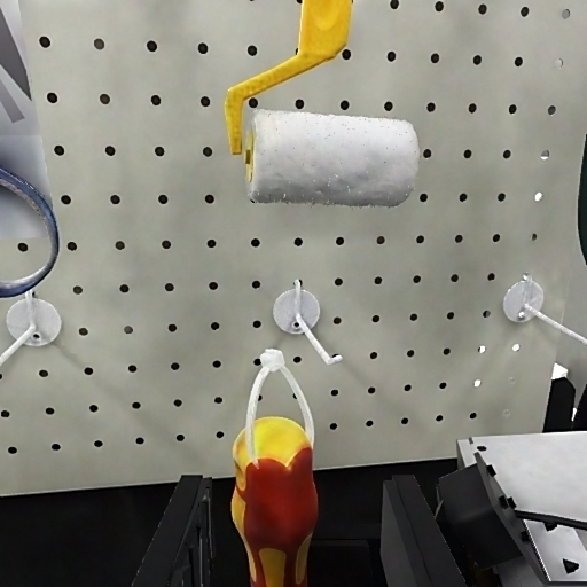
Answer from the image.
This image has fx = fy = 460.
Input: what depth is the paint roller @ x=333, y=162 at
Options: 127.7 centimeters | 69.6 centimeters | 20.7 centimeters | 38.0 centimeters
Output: 20.7 centimeters
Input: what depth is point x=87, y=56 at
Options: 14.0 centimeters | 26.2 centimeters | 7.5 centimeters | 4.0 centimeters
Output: 26.2 centimeters
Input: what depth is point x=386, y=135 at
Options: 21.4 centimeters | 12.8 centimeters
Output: 21.4 centimeters
